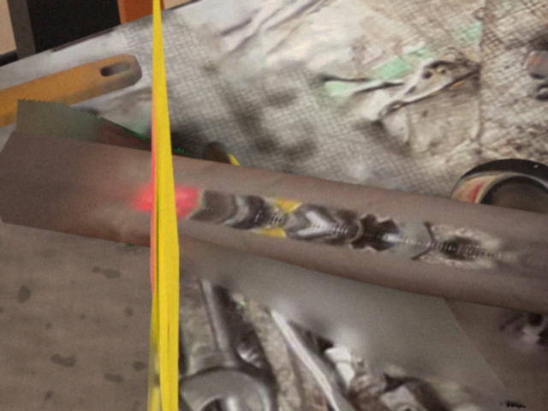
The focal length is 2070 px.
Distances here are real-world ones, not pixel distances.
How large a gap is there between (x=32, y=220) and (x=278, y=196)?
0.120m

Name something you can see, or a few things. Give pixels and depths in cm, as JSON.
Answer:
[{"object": "flat yellow panel", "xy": [168, 335], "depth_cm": 80.3}]

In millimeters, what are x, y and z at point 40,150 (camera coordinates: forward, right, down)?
(929, -105, -25)

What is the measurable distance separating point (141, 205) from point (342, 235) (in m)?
0.092

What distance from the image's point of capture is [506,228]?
0.871 m

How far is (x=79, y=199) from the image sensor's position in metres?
0.916

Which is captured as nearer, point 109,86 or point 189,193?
point 189,193

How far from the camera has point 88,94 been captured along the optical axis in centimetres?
101.2

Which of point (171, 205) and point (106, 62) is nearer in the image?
point (171, 205)

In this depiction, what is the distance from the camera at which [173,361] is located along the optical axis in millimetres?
776

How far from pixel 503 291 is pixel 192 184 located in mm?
144

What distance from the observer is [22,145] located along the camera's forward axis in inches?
36.69

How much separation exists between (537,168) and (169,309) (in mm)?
215

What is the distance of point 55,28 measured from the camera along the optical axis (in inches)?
49.37

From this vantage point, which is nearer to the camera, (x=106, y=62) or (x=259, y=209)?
(x=259, y=209)

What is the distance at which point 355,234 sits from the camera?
2.880 ft

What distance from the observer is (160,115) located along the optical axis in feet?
2.817

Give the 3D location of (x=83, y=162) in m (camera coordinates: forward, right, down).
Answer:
(0.921, -0.085, -0.019)
